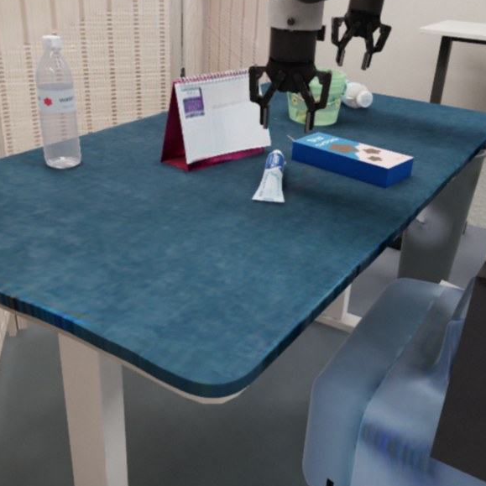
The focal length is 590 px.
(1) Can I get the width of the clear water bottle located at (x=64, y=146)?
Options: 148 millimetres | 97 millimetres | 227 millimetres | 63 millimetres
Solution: 63 millimetres
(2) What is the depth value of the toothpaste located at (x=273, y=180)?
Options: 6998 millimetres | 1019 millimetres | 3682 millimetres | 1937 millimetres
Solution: 1019 millimetres
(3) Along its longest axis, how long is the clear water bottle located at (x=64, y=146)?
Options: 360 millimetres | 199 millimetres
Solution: 199 millimetres
